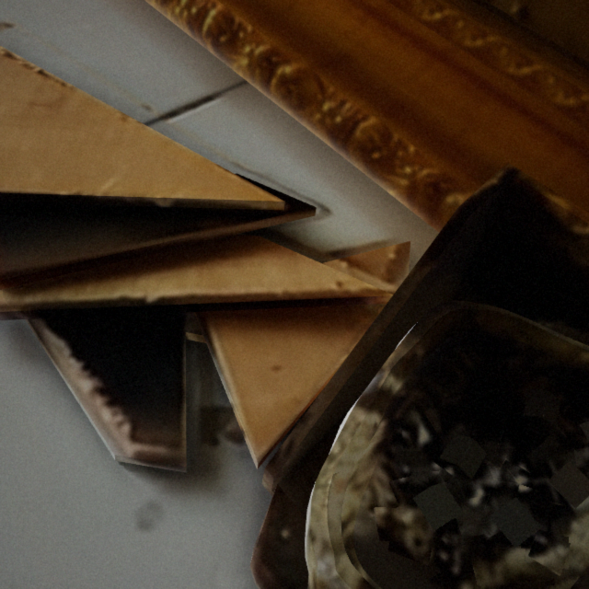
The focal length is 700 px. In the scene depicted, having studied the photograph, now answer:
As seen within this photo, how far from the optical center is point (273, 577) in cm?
18.2

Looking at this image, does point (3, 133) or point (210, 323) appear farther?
point (3, 133)

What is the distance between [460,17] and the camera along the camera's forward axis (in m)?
0.24

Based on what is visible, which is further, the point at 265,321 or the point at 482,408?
the point at 265,321

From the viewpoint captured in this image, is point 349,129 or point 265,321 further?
point 349,129

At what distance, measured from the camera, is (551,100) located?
0.23 m

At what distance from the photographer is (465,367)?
201 millimetres

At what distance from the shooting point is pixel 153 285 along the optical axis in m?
0.23

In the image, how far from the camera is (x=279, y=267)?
238 millimetres

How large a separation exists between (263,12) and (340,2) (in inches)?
1.20

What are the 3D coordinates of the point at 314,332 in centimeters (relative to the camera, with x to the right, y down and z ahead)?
(0.6, 1.2, 22.8)

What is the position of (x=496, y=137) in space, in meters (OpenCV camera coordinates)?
(0.068, -0.053, 0.234)

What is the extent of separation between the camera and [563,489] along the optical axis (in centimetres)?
17.5

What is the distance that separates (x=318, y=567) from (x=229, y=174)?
15.5 cm

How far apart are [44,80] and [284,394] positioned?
6.95 inches

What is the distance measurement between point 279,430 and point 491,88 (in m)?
0.14

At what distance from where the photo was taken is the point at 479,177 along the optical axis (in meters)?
0.23
